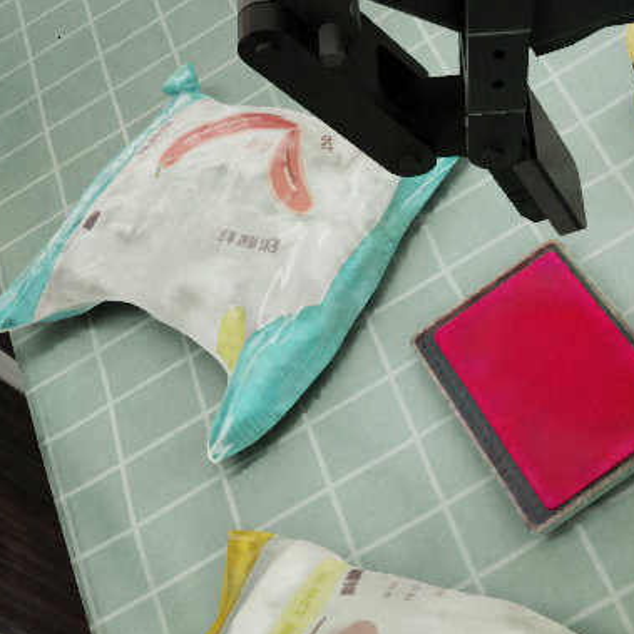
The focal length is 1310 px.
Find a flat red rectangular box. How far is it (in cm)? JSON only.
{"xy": [542, 439], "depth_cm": 54.7}
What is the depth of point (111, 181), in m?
0.692
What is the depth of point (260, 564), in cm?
55.2
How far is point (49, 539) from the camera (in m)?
1.141
